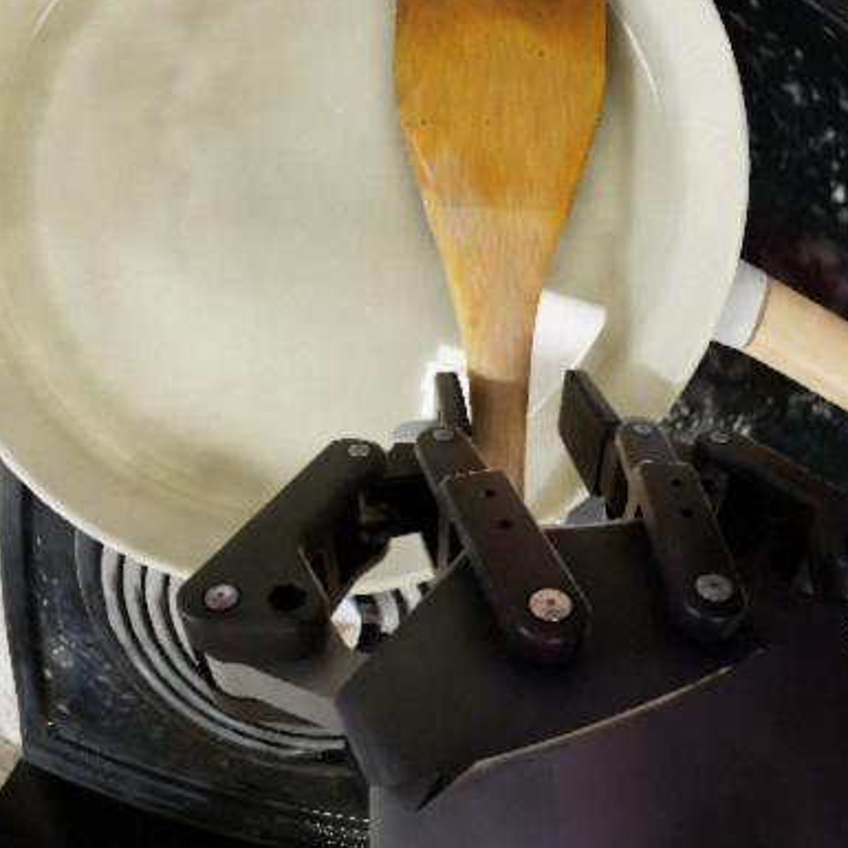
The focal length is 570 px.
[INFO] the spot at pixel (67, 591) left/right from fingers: 20.9 cm left
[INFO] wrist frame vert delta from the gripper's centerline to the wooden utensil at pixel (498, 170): 6.6 cm up
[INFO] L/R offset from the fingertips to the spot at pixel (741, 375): 12.0 cm right
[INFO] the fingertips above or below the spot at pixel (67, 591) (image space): above
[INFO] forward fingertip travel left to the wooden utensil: 3.4 cm
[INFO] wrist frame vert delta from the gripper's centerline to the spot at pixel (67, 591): 11.8 cm down
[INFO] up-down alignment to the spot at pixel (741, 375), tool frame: 1.7 cm down
